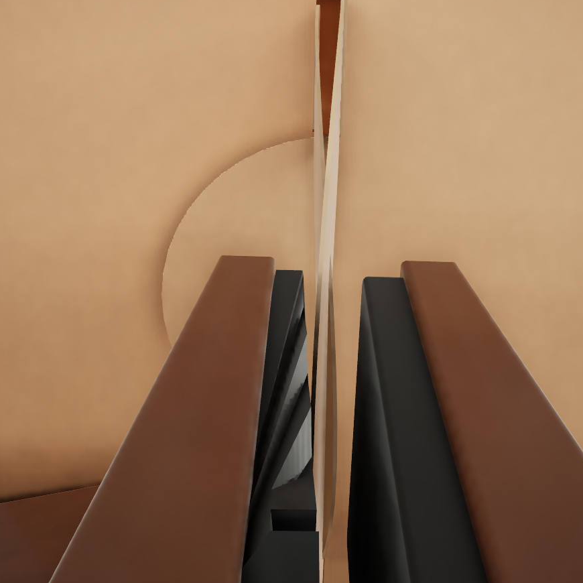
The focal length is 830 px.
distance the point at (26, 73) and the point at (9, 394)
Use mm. 44 millimetres.
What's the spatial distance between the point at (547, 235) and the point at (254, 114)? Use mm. 40 millimetres.
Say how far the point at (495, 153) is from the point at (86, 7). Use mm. 54 millimetres.
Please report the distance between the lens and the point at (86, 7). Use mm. 103 millimetres.
